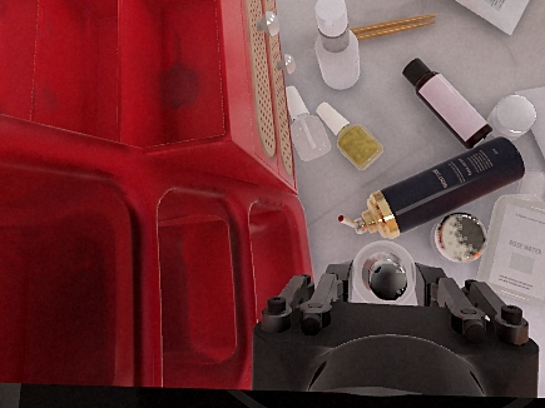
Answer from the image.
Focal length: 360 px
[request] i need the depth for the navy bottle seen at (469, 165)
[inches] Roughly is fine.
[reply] about 11 in
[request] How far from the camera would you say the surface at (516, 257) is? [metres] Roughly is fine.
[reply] about 0.26 m
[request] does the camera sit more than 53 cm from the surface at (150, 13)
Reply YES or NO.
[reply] NO
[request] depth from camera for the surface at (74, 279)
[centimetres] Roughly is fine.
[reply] about 25 cm
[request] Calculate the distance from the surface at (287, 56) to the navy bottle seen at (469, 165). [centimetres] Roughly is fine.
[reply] about 18 cm
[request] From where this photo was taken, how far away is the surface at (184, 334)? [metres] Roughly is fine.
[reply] about 0.34 m
